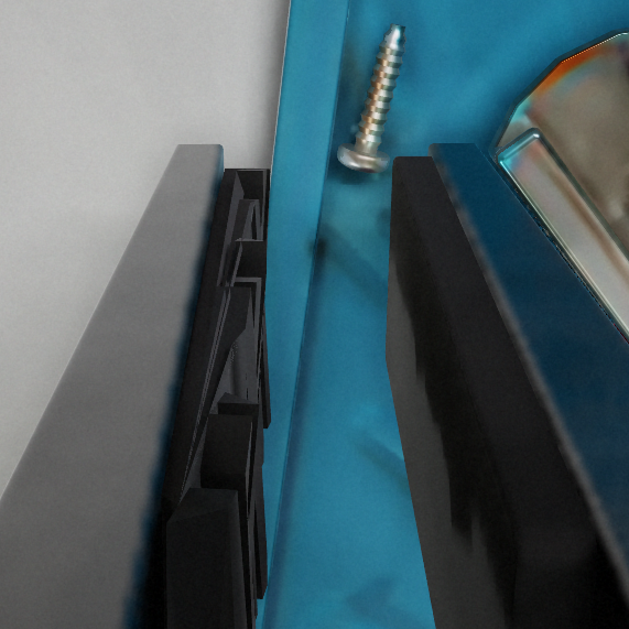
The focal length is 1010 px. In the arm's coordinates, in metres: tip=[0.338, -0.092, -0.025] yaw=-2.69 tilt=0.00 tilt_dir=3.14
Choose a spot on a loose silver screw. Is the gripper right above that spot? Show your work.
Loose silver screw: at (370, 129)
Where the gripper would land: (317, 197)
Gap right in the picture ≈ 0.005 m
Gap up in the picture ≈ 0.008 m
Picture right, in the arm's axes = (cos(yaw), sin(yaw)) = (cos(-2.69), sin(-2.69)) = (-0.900, -0.436)
Picture up, in the arm's axes = (-sin(yaw), cos(yaw)) = (0.436, -0.900)
Move = gap right × picture right + gap up × picture up = 0.005 × (-0.900, -0.436) + 0.008 × (0.436, -0.900) = (-0.001, -0.009) m
Target = tip + move = (0.338, -0.092) + (-0.001, -0.009) = (0.337, -0.101) m
Length of the move = √((-0.001)² + (-0.009)²) = 0.009 m
Lined up (within 0.02 m)? 0.009 < 0.02, so yes
